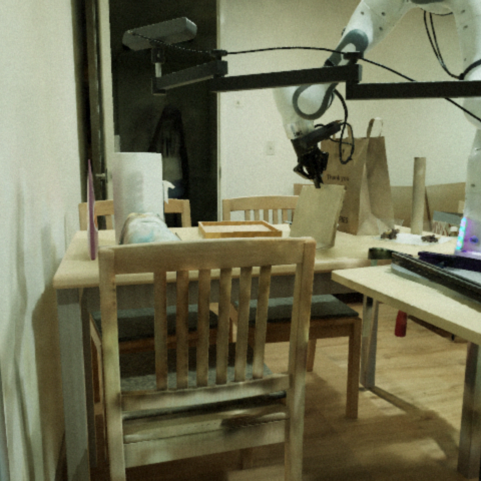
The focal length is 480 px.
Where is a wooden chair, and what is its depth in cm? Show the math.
Position in the image: (217, 388)
Opposite edges: (103, 358), (306, 358)
Size in pixels = 306 − 103 = 203 px
Real size ≈ 46.6 cm
Distance = focal length × real size / size in pixels = 480 × 46.6 / 203 = 110.2 cm
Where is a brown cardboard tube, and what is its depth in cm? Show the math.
Position in the image: (420, 186)
Opposite edges: (416, 234), (420, 157)
Size in pixels = √((420 − 416)² + (234 − 157)²) = 77 px
Real size ≈ 27.7 cm
Distance = focal length × real size / size in pixels = 480 × 27.7 / 77 = 172.7 cm
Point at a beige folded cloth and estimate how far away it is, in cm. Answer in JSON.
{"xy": [320, 214], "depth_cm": 151.7}
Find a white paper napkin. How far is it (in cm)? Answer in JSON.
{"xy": [417, 241], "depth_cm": 161.6}
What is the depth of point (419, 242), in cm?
160.3
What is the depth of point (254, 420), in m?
1.158
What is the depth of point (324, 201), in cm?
151.6
